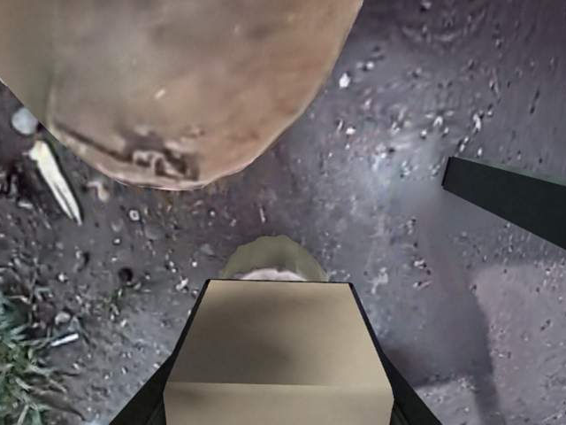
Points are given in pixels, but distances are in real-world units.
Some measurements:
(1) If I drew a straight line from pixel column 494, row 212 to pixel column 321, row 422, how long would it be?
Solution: Around 30.2 cm.
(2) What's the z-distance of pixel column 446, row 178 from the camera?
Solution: Around 39.0 cm.
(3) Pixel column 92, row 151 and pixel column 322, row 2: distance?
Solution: Around 12.2 cm.
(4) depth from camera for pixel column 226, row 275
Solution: Around 36.8 cm.
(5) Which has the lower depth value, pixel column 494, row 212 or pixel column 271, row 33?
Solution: Pixel column 271, row 33.
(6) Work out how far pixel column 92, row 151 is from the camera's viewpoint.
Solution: Around 14.2 cm.
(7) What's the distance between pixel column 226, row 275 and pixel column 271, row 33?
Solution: Around 29.3 cm.
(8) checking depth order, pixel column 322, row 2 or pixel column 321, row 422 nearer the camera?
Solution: Pixel column 321, row 422.
